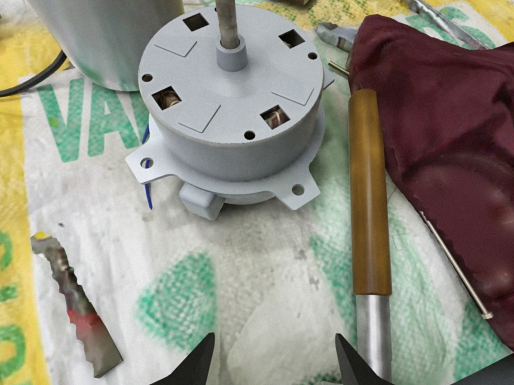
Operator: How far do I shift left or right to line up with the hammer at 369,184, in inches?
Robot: Right 2.6 inches.
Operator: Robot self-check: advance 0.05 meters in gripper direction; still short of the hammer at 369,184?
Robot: Yes.
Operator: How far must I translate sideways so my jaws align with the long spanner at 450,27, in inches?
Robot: Right 7.3 inches.
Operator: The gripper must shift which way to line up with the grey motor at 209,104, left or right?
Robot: Left.
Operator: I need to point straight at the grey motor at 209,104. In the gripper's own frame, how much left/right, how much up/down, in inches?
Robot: Left 1.3 inches; up 3.9 inches.
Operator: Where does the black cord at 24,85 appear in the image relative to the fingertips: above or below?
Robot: Above.
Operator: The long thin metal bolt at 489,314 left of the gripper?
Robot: No.
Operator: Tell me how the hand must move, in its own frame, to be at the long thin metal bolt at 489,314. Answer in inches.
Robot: Right 5.9 inches; down 1.4 inches; forward 2.7 inches.
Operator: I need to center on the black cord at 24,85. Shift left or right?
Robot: Left.
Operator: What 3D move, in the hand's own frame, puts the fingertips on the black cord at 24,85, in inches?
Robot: Left 8.3 inches; up 4.9 inches; forward 6.0 inches.
